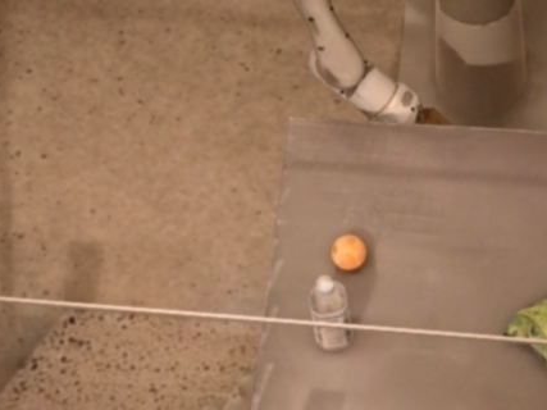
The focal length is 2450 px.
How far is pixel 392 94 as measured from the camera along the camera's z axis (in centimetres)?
429.5

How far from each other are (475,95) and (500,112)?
9.3 centimetres

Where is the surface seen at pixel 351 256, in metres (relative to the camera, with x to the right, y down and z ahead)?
(0.130, 0.086, 4.058)

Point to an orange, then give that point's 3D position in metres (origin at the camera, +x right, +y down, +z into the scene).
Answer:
[349, 249], at (0.125, 0.073, 4.057)

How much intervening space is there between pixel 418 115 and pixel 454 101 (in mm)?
495

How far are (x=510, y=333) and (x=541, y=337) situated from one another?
0.051 metres

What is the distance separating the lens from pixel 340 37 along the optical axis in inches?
166.34

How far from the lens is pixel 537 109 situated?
4.854 m

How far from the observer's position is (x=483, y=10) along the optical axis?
14.664ft

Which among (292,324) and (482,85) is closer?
(292,324)

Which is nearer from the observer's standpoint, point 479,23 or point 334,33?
point 334,33

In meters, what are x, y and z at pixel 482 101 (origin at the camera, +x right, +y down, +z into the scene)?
(0.406, -0.200, 4.758)

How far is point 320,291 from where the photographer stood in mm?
3871

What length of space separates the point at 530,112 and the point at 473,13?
1.420 feet

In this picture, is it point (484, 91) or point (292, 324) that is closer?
point (292, 324)

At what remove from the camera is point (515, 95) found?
4.794 metres

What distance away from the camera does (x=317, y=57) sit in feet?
13.949

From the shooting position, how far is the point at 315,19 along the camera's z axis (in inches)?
166.00
